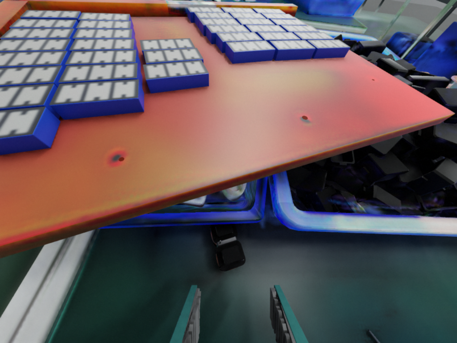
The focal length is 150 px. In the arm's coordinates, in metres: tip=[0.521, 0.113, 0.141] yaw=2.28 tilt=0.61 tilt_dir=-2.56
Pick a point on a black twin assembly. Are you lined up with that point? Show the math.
Black twin assembly: pixel (224, 234)
Going straight down, the gripper lands at: (227, 290)
Error right in the picture ≈ -0.007 m
Error up in the picture ≈ 0.053 m
Picture right, in the arm's axes = (cos(yaw), sin(yaw)) = (cos(2.28), sin(2.28)) = (-0.651, 0.759)
Picture up, in the arm's axes = (-sin(yaw), cos(yaw)) = (-0.759, -0.651)
Move = error right × picture right + error up × picture up = -0.007 × (-0.651, 0.759) + 0.053 × (-0.759, -0.651) = (-0.036, -0.040) m
Target = tip + move = (0.521, 0.113) + (-0.036, -0.040) = (0.485, 0.073) m
Length of the move = √((-0.036)² + (-0.040)²) = 0.054 m
Lined up (within 0.02 m)? 0.054 ≥ 0.02, so no
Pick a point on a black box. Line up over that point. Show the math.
Black box: pixel (383, 172)
Going straight down, the gripper lands at: (227, 290)
Error right in the picture ≈ 0.188 m
Error up in the picture ≈ 0.122 m
Picture right, in the arm's axes = (cos(yaw), sin(yaw)) = (cos(2.28), sin(2.28)) = (-0.651, 0.759)
Picture up, in the arm's axes = (-sin(yaw), cos(yaw)) = (-0.759, -0.651)
Move = error right × picture right + error up × picture up = 0.188 × (-0.651, 0.759) + 0.122 × (-0.759, -0.651) = (-0.215, 0.063) m
Target = tip + move = (0.521, 0.113) + (-0.215, 0.063) = (0.306, 0.176) m
Length of the move = √((-0.215)² + 0.063²) = 0.224 m
Already lined up (within 0.02 m)? 0.224 ≥ 0.02, so no
